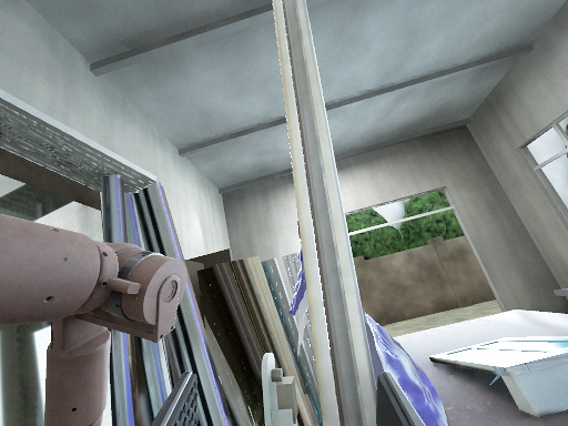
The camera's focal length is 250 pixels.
Determine the lateral and vertical displacement of the end effector required to align it with point 313,132 in the gripper frame.
=> 24 mm right, 146 mm up
Tool tip moves 19 mm along its heading. Still short of the white window lock afterwards? Reply YES or NO.
=> YES
What lateral correction lines the TCP up with point 318,338?
=> 19 mm right
How far off is point 283,0 from the hand's fingertips?
=> 353 mm
How far ahead along the tool axis is point 318,338 from the TCP?
=> 29 mm
